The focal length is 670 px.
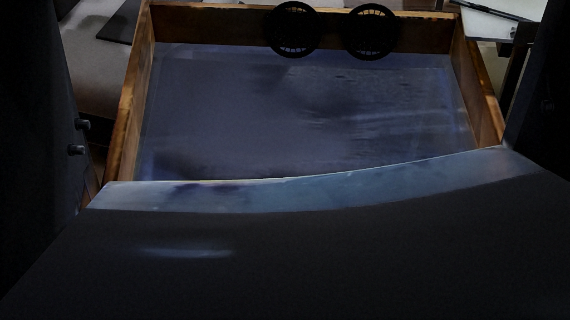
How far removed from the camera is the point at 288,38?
1.17m

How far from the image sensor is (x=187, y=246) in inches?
23.27

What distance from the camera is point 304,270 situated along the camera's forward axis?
0.53 meters

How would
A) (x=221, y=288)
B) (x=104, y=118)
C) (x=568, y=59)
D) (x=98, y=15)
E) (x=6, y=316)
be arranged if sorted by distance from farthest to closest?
(x=98, y=15) > (x=104, y=118) > (x=568, y=59) > (x=221, y=288) > (x=6, y=316)

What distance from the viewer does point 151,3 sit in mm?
1134

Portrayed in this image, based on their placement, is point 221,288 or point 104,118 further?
point 104,118

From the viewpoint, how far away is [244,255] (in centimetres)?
56.6

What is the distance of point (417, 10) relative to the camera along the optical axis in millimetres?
1700

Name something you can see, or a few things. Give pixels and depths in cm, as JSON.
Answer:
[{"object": "black slotted disc", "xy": [291, 28], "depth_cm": 113.4}]

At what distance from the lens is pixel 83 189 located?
0.79 metres

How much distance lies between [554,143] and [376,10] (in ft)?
1.64

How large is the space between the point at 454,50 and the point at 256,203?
544mm

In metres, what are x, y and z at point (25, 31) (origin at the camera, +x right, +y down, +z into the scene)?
(-0.220, -0.109, 0.567)

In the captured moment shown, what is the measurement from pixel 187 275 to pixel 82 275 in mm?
81

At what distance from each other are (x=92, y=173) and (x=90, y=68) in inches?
17.66

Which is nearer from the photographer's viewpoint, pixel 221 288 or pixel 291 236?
pixel 221 288

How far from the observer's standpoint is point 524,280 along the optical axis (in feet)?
1.53

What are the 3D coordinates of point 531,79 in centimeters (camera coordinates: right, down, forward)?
(27.9, -9.1, 75.5)
